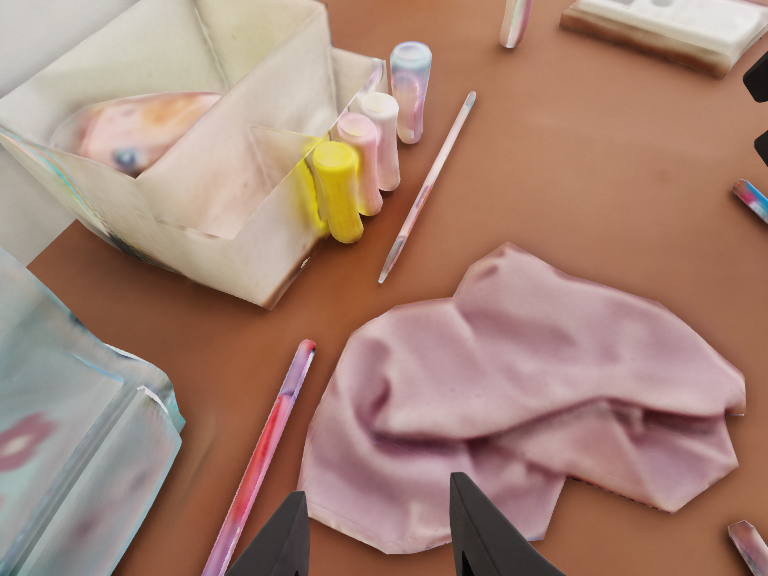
Of the dusty pink cloth at column 496, row 369 and the pen at column 752, row 552, the one closer to the gripper's fingertips is the dusty pink cloth.
Of the purple red pen at column 235, row 529 and the standing marker at column 515, row 9, the one closer to the gripper's fingertips is the purple red pen.
Of point column 105, row 45 and point column 712, row 413, the one closer to the gripper's fingertips is point column 712, row 413.
The distance from the fingertips to point column 690, row 376 is 7.3 inches.
